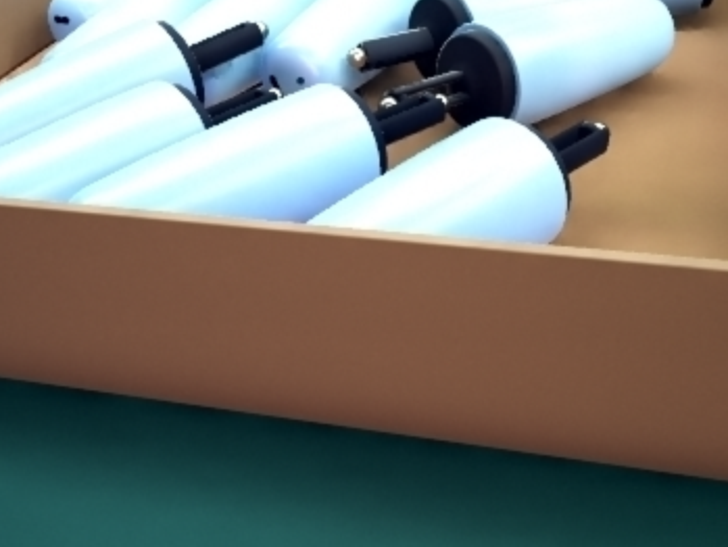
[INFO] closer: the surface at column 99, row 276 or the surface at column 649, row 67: the surface at column 99, row 276
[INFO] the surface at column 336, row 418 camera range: 258 mm
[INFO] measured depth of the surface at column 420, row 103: 359 mm
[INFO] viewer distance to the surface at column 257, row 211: 307 mm
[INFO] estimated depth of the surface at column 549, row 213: 296 mm
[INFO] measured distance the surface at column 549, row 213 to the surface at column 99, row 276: 122 mm
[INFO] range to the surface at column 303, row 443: 255 mm
